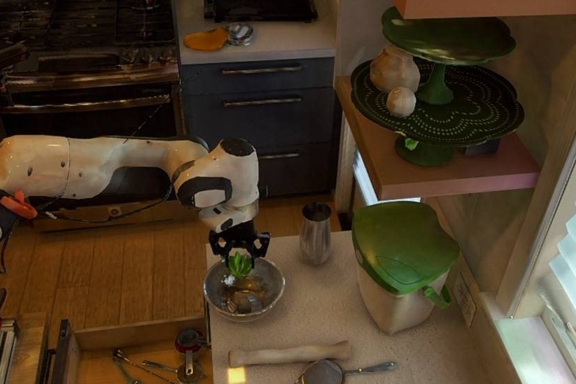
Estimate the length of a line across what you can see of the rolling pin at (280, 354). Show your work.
Actual size ~ 27.6 cm
Opposite edges: (228, 358), (350, 349)
Apparent size = sqrt((350 - 228)**2 + (358 - 349)**2) = 122 px
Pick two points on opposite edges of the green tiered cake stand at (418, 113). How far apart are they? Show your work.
Actual size ~ 28.5 cm
Opposite edges: (357, 110), (523, 120)
Apparent size = sqrt((523 - 357)**2 + (120 - 110)**2) = 166 px
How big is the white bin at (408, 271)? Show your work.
Actual size ~ 29.8 cm
Opposite edges: (387, 201), (426, 318)
Apparent size = sqrt((426 - 387)**2 + (318 - 201)**2) = 123 px
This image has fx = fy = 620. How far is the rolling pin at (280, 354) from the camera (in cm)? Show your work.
Distance from the camera = focal length * actual size / apparent size = 620 * 27.6 / 122 = 140.3 cm
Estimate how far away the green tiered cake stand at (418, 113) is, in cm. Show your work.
Distance from the camera = focal length * actual size / apparent size = 620 * 28.5 / 166 = 106.4 cm
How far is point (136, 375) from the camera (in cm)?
172.7
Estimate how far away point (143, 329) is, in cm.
176.4
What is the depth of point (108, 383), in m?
1.705
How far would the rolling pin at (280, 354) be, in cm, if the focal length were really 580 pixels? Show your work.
Distance from the camera = focal length * actual size / apparent size = 580 * 27.6 / 122 = 131.2 cm
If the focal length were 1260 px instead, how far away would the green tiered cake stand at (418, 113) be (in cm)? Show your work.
Distance from the camera = focal length * actual size / apparent size = 1260 * 28.5 / 166 = 216.3 cm
